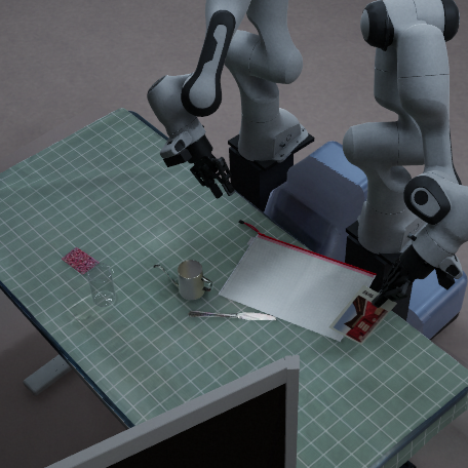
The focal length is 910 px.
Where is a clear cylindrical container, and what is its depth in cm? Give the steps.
Location: (98, 286)
Opposite edges: (97, 265), (105, 306)
Span in the image = √((105 − 97)² + (306 − 265)²) = 42 px
Actual span ≈ 11.2 cm
Distance from the camera = focal length × actual span / span in the image = 910 × 11.2 / 42 = 242.7 cm
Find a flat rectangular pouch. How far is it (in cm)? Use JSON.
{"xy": [322, 282], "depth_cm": 238.0}
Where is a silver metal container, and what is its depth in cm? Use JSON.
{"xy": [186, 274], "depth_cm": 239.3}
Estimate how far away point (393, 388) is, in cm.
214.9
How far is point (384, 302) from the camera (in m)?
2.08
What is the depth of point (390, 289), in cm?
208.9
